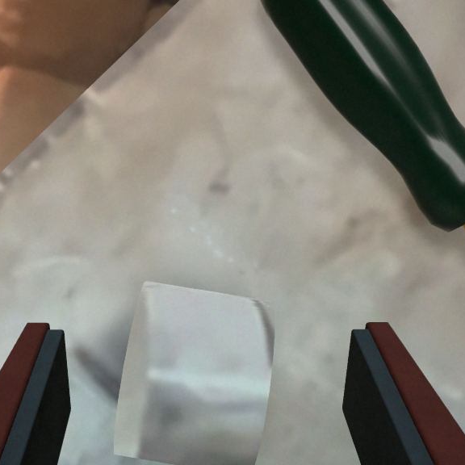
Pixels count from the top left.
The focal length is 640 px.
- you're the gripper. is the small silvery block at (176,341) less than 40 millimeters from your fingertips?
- yes
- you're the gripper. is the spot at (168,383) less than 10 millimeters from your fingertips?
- no
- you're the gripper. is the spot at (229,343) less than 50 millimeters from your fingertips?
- yes
